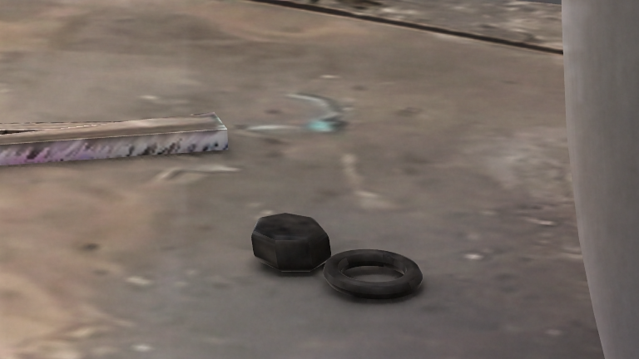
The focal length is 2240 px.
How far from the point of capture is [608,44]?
286 millimetres

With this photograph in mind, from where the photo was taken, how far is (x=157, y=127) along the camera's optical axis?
61.5 centimetres

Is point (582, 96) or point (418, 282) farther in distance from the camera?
point (418, 282)

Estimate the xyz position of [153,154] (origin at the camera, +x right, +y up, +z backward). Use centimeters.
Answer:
(-4.5, 0.7, -61.1)

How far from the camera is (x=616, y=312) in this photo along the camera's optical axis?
11.75 inches

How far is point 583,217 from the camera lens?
322 mm

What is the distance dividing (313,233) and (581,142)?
8.42 inches

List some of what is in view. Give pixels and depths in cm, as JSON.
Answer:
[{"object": "flat metal bar", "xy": [31, 150], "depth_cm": 60.6}]

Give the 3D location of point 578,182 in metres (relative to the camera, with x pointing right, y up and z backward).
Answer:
(0.038, 0.000, -0.326)

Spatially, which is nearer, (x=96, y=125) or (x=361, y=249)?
(x=361, y=249)

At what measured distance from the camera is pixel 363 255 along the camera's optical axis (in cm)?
52.5

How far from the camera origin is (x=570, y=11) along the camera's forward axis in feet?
1.074

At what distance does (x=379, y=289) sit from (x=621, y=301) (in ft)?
0.708

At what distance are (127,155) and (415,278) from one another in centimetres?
12.6

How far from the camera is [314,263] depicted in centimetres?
52.5

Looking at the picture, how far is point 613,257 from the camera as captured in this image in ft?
0.965

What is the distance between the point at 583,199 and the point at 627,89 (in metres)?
0.045

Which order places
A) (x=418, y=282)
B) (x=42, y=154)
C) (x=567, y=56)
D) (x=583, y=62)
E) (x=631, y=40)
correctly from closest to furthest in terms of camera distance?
(x=631, y=40), (x=583, y=62), (x=567, y=56), (x=418, y=282), (x=42, y=154)
